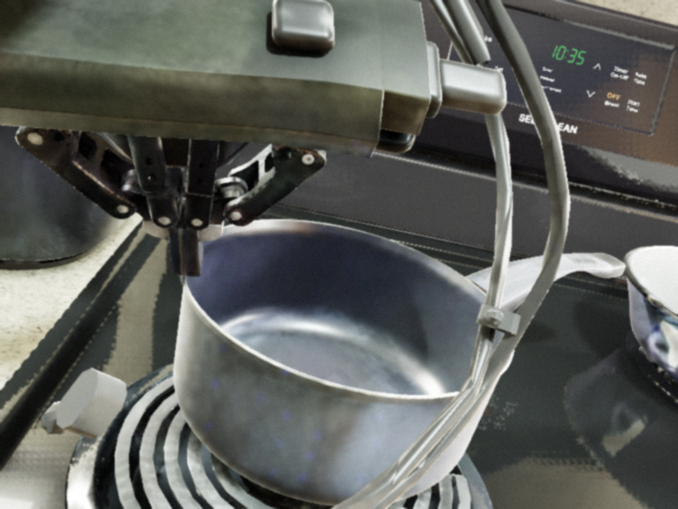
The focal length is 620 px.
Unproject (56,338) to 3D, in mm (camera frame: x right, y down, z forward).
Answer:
(-179, 53, 396)

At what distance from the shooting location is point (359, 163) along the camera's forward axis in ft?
2.261

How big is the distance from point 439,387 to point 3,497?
0.866ft

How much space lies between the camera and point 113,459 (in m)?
0.343

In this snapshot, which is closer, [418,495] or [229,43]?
[229,43]

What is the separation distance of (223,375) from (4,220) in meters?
0.354

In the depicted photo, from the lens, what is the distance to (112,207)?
0.281m

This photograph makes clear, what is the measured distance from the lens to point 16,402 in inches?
13.31

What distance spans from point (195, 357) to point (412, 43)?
213 mm

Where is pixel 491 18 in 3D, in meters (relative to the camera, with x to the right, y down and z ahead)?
(0.043, -0.066, 0.175)

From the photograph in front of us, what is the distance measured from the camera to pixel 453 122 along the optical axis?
25.79 inches

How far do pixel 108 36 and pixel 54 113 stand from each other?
2.2 cm

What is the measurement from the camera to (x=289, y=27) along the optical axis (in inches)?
5.52

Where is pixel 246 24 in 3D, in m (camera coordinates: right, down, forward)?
(-0.021, -0.053, 0.144)

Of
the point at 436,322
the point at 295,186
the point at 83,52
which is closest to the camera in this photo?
the point at 83,52

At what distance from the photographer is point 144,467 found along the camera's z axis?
12.42 inches

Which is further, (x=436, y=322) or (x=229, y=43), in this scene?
(x=436, y=322)

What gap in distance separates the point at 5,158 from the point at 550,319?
52.1 centimetres

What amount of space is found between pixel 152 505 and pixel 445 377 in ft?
0.690

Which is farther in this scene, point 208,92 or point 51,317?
point 51,317

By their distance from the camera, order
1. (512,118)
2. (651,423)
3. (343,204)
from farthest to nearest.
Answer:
(343,204) → (512,118) → (651,423)

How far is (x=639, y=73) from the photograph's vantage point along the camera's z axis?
658 millimetres

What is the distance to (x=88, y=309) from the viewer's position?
0.433 metres
